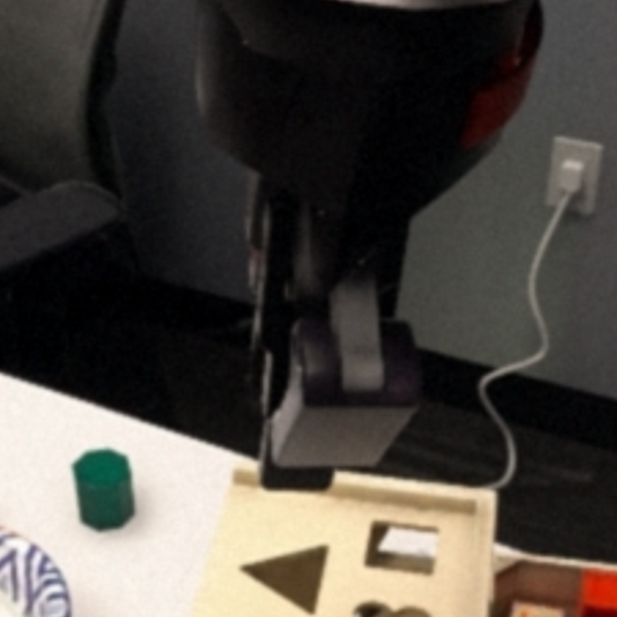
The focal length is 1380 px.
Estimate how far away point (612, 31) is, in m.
1.733
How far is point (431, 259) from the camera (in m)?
2.065
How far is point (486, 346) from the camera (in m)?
2.107
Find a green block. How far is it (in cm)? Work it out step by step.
Pixel: (111, 497)
Edge pixels: (98, 450), (110, 529)
Size in pixels = √((110 - 98)² + (529 - 450)²) = 80 px
True size ≈ 5.2 cm
Depth = focal length · true size / size in pixels = 1380 · 5.2 / 80 = 89.7 cm
